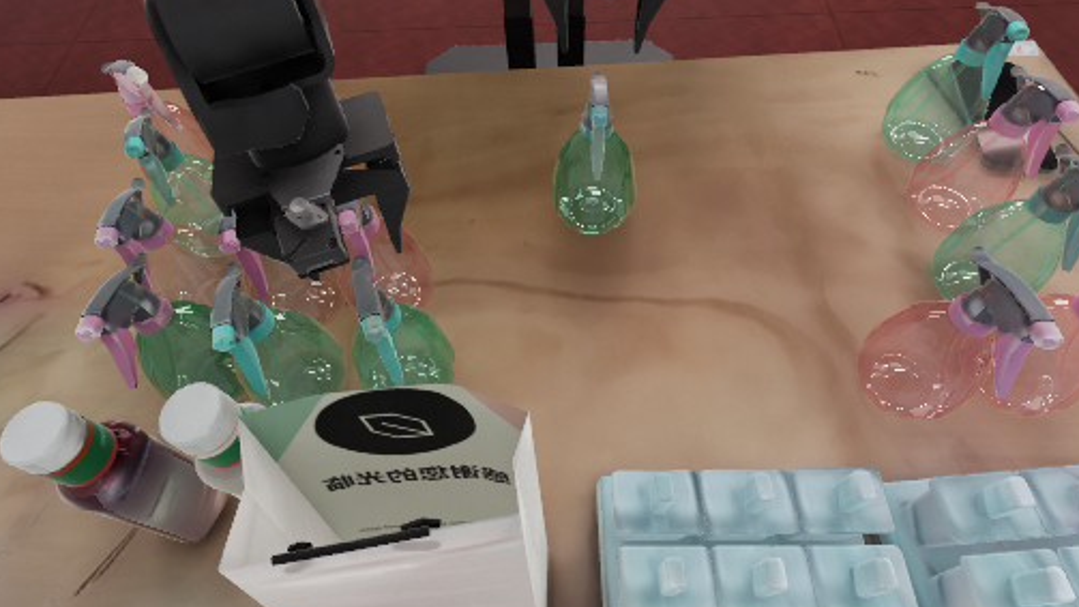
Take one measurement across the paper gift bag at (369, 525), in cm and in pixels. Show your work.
Actual size ≈ 19.2 cm
Endpoints: (231, 529), (544, 521)
Apparent size = √((544 - 231)² + (529 - 521)²) = 313 px
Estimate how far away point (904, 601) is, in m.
0.421
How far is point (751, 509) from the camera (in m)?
0.441
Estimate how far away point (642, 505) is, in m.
0.462
